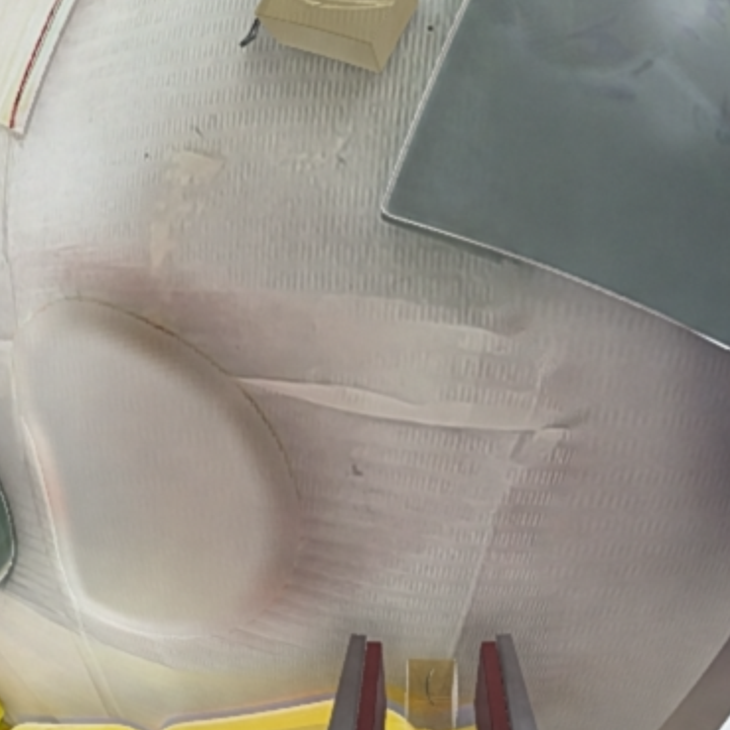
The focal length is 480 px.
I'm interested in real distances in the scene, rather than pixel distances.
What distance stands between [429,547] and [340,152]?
0.262 ft

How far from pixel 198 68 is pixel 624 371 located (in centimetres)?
10.1

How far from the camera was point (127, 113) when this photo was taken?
0.268 feet

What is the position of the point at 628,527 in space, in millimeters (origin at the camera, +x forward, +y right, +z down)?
(90, 57, 35)

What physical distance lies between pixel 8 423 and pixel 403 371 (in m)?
0.104

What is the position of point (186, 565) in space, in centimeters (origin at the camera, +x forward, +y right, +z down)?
(10.7, -4.5, 4.8)

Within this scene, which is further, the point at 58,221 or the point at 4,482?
the point at 4,482

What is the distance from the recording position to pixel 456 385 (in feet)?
0.287

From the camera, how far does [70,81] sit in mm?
81

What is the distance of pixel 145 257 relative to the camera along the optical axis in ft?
0.291

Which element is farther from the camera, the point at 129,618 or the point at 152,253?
the point at 129,618

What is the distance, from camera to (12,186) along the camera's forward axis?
0.289ft

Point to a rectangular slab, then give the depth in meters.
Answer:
[705, 26], 0.057 meters

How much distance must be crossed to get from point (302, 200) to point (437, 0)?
4.5 cm

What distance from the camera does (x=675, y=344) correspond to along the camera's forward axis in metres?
0.080

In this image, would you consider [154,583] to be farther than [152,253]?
Yes

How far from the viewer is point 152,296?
0.297ft

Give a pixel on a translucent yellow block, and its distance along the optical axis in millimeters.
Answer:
[350, 0], 60 millimeters

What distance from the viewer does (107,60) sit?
3.11 inches
